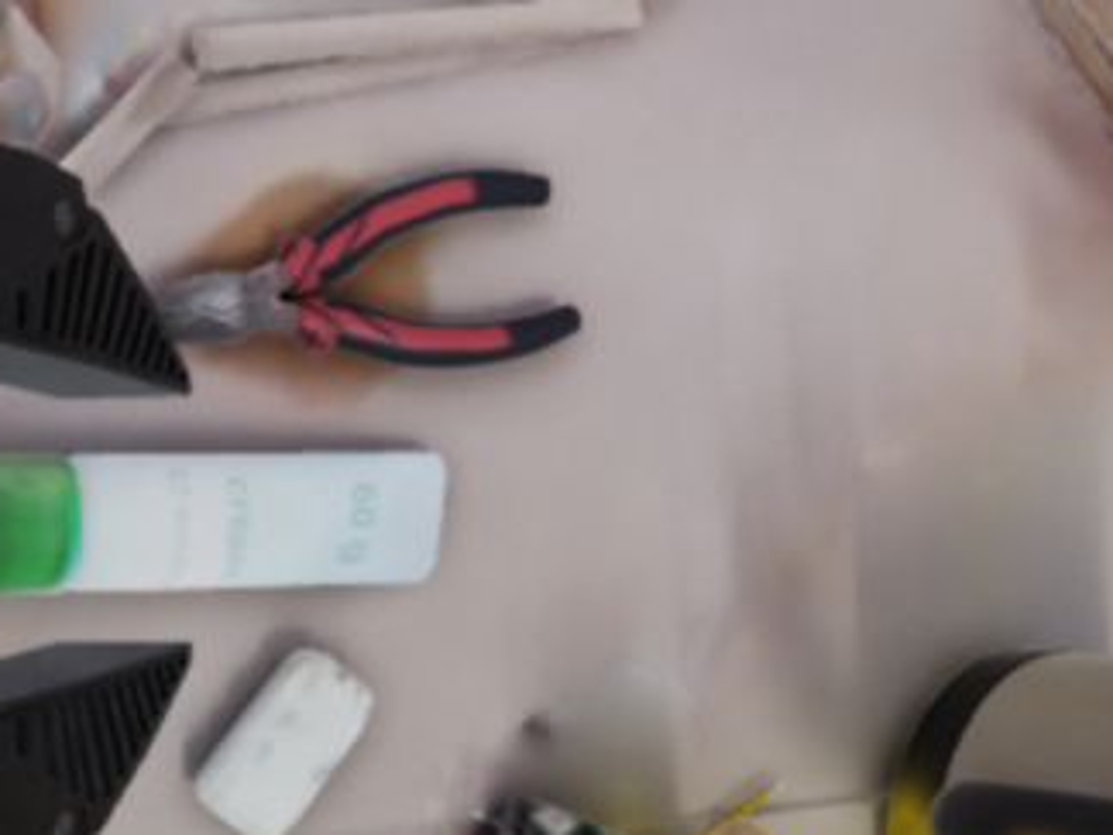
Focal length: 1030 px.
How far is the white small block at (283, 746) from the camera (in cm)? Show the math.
Physical size ≈ 4.9 cm
Endpoints: (228, 821), (343, 668)
Size in the image = √((343 − 228)² + (821 − 668)²) = 191 px
Depth = focal length × physical size / size in the image = 1030 × 4.9 / 191 = 26.4 cm
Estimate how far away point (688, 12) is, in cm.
37.8
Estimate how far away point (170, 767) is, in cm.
27.8
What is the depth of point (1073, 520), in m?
0.476
